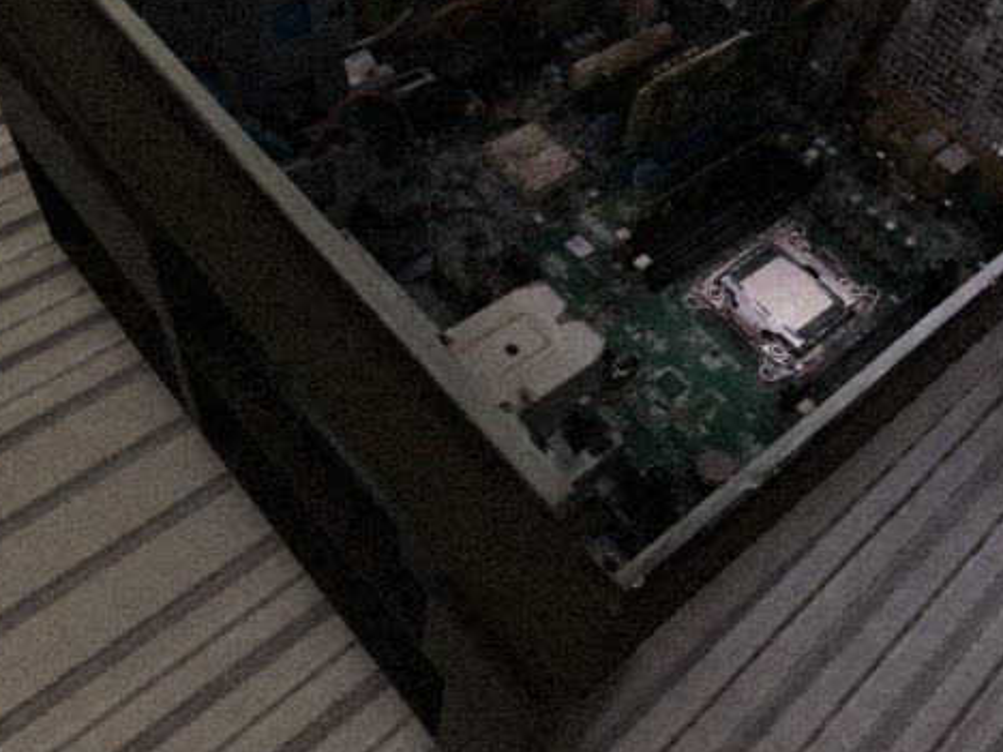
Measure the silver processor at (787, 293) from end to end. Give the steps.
Real size ≈ 5.3 cm
Endpoints: (749, 261), (821, 323)
Size in the image = √((821 - 749)² + (323 - 261)²) = 95 px
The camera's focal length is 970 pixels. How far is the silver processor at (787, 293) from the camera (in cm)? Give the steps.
Distance from the camera = focal length × real size / size in the image = 970 × 5.3 / 95 = 54.1 cm
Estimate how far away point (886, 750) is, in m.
0.427
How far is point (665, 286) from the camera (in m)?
0.534
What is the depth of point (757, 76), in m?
0.604
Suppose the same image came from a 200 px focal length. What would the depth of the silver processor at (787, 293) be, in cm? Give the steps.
Distance from the camera = focal length × real size / size in the image = 200 × 5.3 / 95 = 11.2 cm
